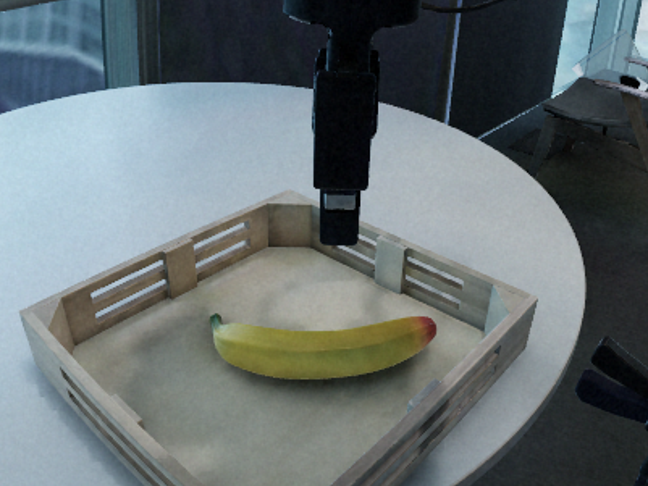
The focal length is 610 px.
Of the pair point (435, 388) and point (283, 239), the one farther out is point (283, 239).
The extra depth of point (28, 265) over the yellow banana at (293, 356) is 5.9 in.
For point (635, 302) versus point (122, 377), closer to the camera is point (122, 377).
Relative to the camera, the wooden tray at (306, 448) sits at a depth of 15.5 in.
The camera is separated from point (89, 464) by 14.9 in.
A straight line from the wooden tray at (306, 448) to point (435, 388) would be 3.8 in long.
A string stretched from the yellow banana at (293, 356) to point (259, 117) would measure 24.4 in.
